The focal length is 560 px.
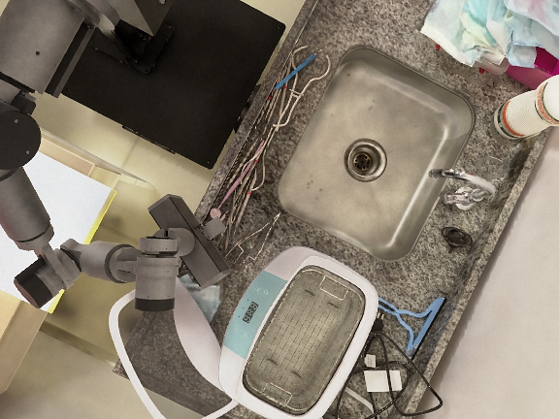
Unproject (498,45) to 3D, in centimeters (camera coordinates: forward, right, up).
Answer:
(98.9, 39.4, 29.6)

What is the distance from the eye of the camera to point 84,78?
1667 millimetres

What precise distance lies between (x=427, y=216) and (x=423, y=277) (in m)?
0.125

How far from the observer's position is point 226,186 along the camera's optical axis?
1107 mm

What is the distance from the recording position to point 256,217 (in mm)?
1112

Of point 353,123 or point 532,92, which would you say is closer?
point 532,92

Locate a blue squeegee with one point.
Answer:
[412, 352]

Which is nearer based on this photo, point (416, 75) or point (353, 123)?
point (416, 75)

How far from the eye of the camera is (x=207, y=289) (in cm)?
109.9

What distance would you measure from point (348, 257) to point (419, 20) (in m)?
0.507

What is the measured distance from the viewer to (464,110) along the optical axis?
1.166 m

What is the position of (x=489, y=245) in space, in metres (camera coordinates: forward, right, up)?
(1.072, 0.409, -0.071)

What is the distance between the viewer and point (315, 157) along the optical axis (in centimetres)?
124.0

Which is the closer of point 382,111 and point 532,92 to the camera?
point 532,92

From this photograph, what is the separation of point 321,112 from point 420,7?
29.9 centimetres

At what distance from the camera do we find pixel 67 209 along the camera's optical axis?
118.7cm

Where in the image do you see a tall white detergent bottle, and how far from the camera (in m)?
(543, 108), 0.928 m

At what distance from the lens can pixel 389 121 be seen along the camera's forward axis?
1.251m

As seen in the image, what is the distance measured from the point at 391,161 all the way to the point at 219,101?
64.7cm
